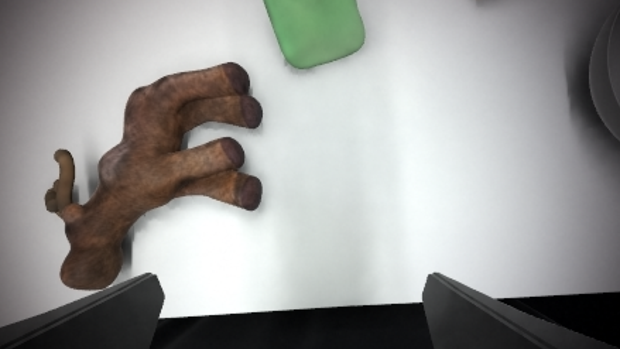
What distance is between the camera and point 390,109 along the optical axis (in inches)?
14.85

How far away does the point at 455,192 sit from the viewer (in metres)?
0.367

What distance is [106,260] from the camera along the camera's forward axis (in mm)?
339

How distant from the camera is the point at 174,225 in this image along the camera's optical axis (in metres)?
0.388

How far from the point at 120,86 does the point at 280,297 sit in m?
0.260

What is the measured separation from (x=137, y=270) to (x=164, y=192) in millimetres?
98

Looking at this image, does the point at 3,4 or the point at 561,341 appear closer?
the point at 561,341

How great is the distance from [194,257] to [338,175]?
15.7 cm

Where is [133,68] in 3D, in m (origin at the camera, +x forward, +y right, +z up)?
(0.403, -0.176, 0.106)

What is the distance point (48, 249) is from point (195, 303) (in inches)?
6.19

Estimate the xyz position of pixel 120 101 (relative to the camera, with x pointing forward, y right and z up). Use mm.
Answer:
(402, -188, 73)

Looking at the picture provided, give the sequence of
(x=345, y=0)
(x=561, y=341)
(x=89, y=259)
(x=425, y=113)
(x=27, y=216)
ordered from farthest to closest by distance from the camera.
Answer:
(x=27, y=216)
(x=425, y=113)
(x=345, y=0)
(x=89, y=259)
(x=561, y=341)

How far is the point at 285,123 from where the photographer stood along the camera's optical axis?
0.385 meters

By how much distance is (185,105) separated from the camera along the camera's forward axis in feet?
1.189

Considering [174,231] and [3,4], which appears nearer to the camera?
[174,231]

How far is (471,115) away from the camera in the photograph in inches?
14.58

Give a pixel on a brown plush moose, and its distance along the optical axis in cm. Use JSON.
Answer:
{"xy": [126, 174], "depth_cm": 33.0}

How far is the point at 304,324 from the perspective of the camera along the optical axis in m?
0.548
